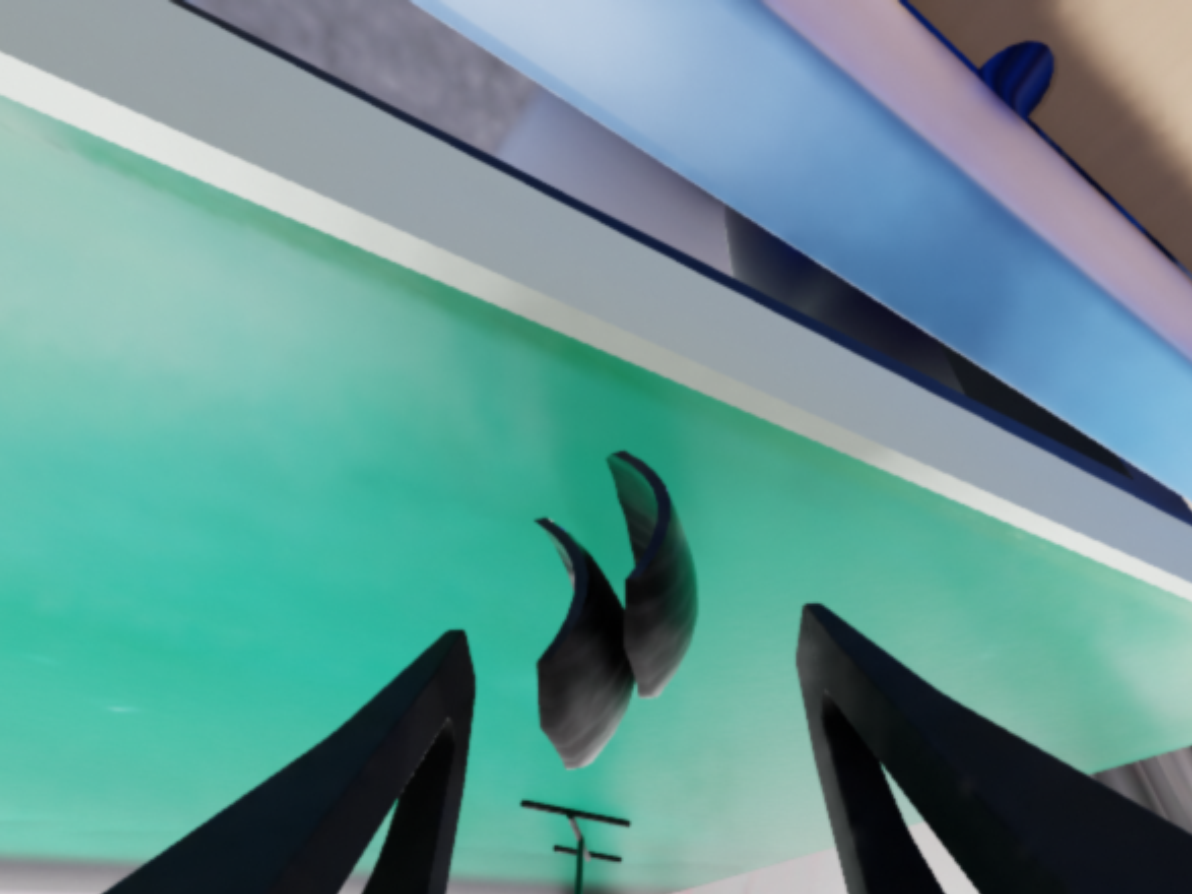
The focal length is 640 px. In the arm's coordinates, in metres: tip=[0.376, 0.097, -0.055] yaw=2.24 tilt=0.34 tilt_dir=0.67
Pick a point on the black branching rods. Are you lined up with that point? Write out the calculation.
Black branching rods: at (579, 852)
Where the gripper would land: (629, 517)
Gap right in the image ≈ -0.033 m
Gap up in the image ≈ -0.277 m
Image right, in the arm's axes = (cos(yaw), sin(yaw)) = (cos(2.24), sin(2.24)) = (-0.620, 0.784)
Image up, in the arm's axes = (-sin(yaw), cos(yaw)) = (-0.784, -0.620)
Move = gap right × image right + gap up × image up = -0.033 × (-0.620, 0.784) + (-0.277) × (-0.784, -0.620) = (0.238, 0.146) m
Target = tip + move = (0.376, 0.097) + (0.238, 0.146) = (0.614, 0.243) m
Distance to move = √(0.238² + 0.146²) = 0.279 m
Lined up (within 0.02 m)? 0.279 ≥ 0.02, so no
